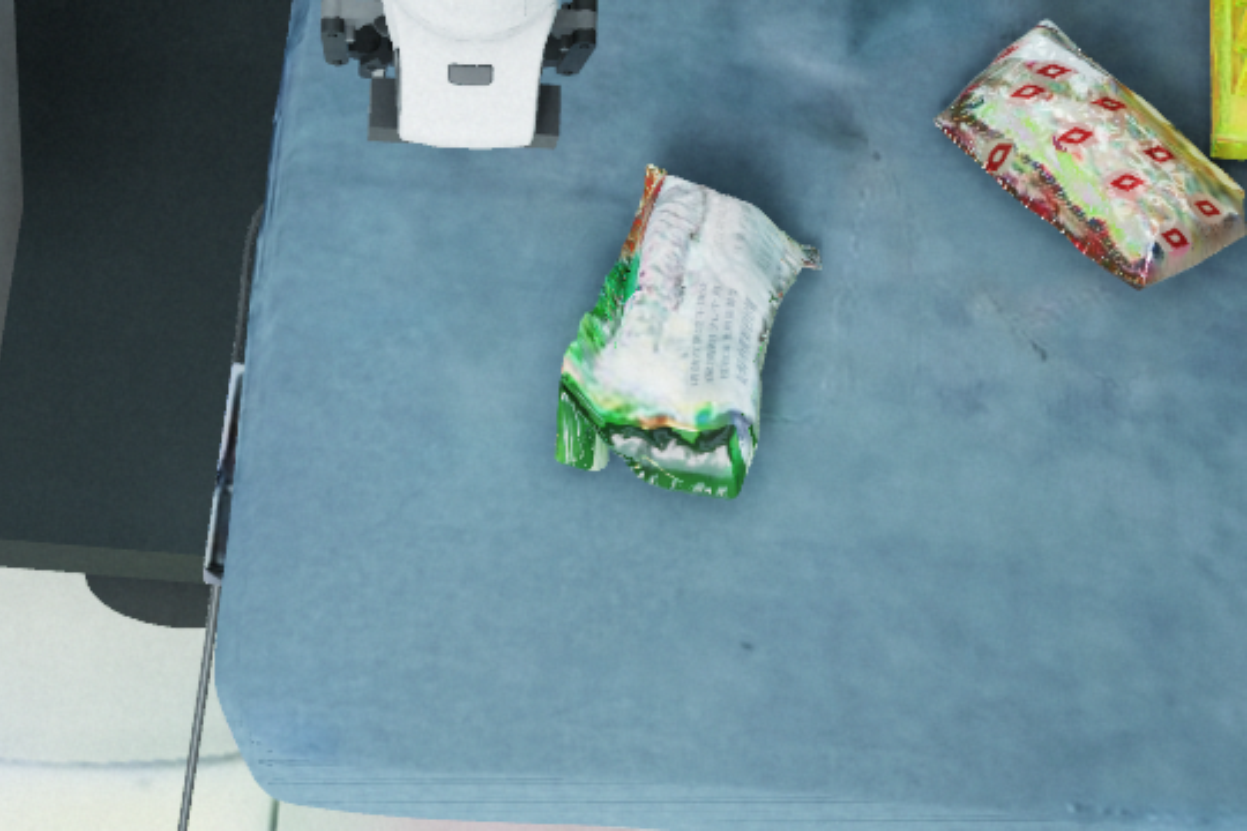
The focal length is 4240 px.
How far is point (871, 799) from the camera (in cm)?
203.9
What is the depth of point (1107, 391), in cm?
216.8
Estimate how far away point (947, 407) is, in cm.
215.6
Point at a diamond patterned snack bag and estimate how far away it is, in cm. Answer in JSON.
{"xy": [1070, 165], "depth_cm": 219.3}
